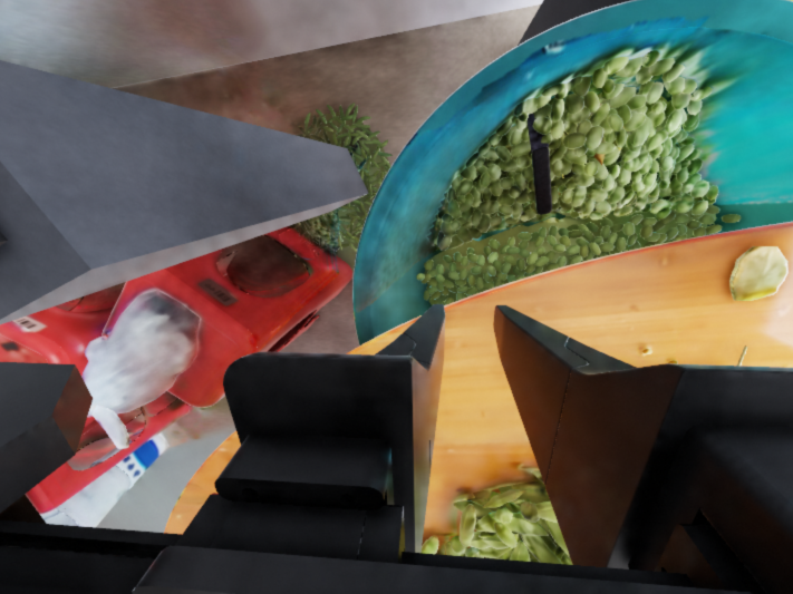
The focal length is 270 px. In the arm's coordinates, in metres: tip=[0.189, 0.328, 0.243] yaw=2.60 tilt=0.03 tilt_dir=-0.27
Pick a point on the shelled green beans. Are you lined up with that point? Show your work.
Shelled green beans: at (618, 213)
Where the gripper would land: (453, 229)
Gap right in the image ≈ 0.163 m
Gap up in the image ≈ 0.016 m
Image right, in the arm's axes = (cos(yaw), sin(yaw)) = (cos(2.60), sin(2.60)) = (-0.857, 0.516)
Image up, in the arm's axes = (-sin(yaw), cos(yaw)) = (-0.516, -0.857)
Move = gap right × image right + gap up × image up = 0.163 × (-0.857, 0.516) + 0.016 × (-0.516, -0.857) = (-0.148, 0.070) m
Target = tip + move = (0.189, 0.328) + (-0.148, 0.070) = (0.041, 0.398) m
Length of the move = √((-0.148)² + 0.070²) = 0.164 m
Lined up (within 0.02 m)? 0.164 ≥ 0.02, so no
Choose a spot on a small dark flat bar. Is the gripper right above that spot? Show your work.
Small dark flat bar: at (539, 149)
Where the gripper would land: (453, 229)
Gap right in the image ≈ 0.069 m
Gap up in the image ≈ 0.074 m
Image right, in the arm's axes = (cos(yaw), sin(yaw)) = (cos(2.60), sin(2.60)) = (-0.857, 0.516)
Image up, in the arm's axes = (-sin(yaw), cos(yaw)) = (-0.516, -0.857)
Move = gap right × image right + gap up × image up = 0.069 × (-0.857, 0.516) + 0.074 × (-0.516, -0.857) = (-0.097, -0.028) m
Target = tip + move = (0.189, 0.328) + (-0.097, -0.028) = (0.092, 0.300) m
Length of the move = √((-0.097)² + (-0.028)²) = 0.101 m
Lined up (within 0.02 m)? 0.101 ≥ 0.02, so no
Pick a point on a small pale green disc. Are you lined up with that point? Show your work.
Small pale green disc: at (758, 261)
Where the gripper would land: (453, 229)
Gap right in the image ≈ 0.142 m
Gap up in the image ≈ 0.014 m, ignoring height (the point only appears below the landing spot because of the viewpoint)
Image right, in the arm's axes = (cos(yaw), sin(yaw)) = (cos(2.60), sin(2.60)) = (-0.857, 0.516)
Image up, in the arm's axes = (-sin(yaw), cos(yaw)) = (-0.516, -0.857)
Move = gap right × image right + gap up × image up = 0.142 × (-0.857, 0.516) + 0.014 × (-0.516, -0.857) = (-0.129, 0.061) m
Target = tip + move = (0.189, 0.328) + (-0.129, 0.061) = (0.060, 0.389) m
Length of the move = √((-0.129)² + 0.061²) = 0.143 m
Lined up (within 0.02 m)? 0.143 ≥ 0.02, so no
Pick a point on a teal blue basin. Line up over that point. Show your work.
Teal blue basin: at (787, 46)
Where the gripper would land: (453, 229)
Gap right in the image ≈ 0.184 m
Gap up in the image ≈ 0.122 m
Image right, in the arm's axes = (cos(yaw), sin(yaw)) = (cos(2.60), sin(2.60)) = (-0.857, 0.516)
Image up, in the arm's axes = (-sin(yaw), cos(yaw)) = (-0.516, -0.857)
Move = gap right × image right + gap up × image up = 0.184 × (-0.857, 0.516) + 0.122 × (-0.516, -0.857) = (-0.221, -0.010) m
Target = tip + move = (0.189, 0.328) + (-0.221, -0.010) = (-0.032, 0.318) m
Length of the move = √((-0.221)² + (-0.010)²) = 0.221 m
Already lined up (within 0.02 m)? 0.221 ≥ 0.02, so no
